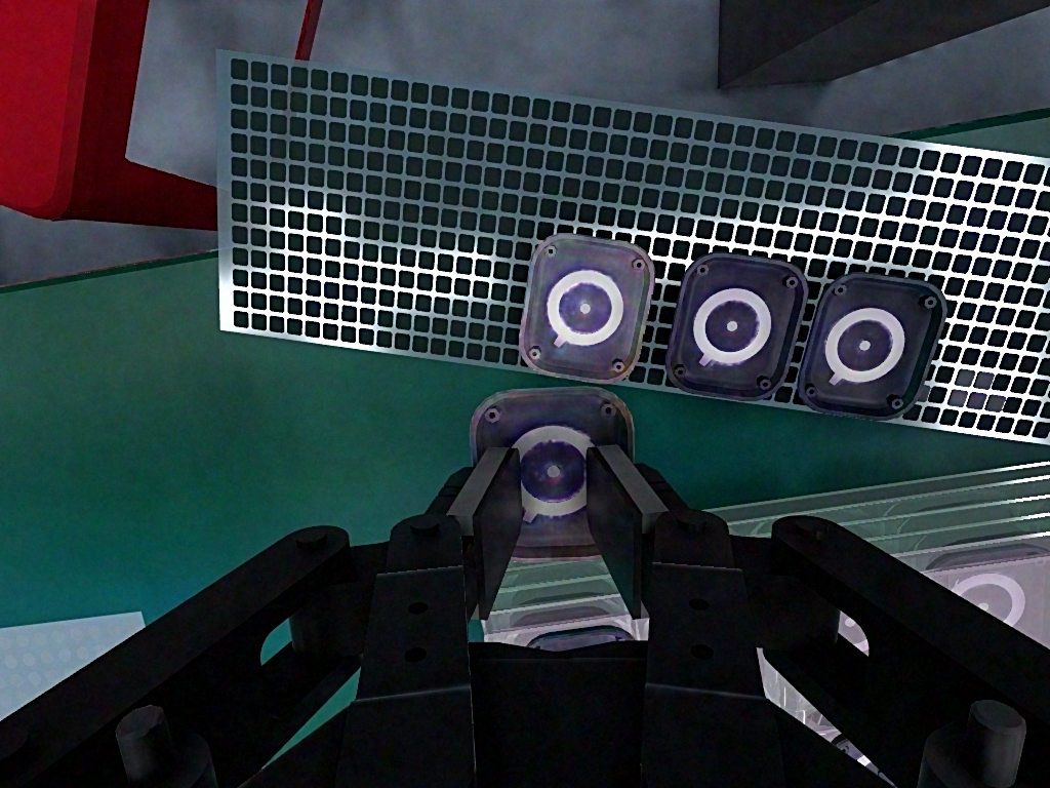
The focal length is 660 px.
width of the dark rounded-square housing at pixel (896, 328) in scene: 1.5 inches
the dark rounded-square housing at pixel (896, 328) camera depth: 7.9 inches
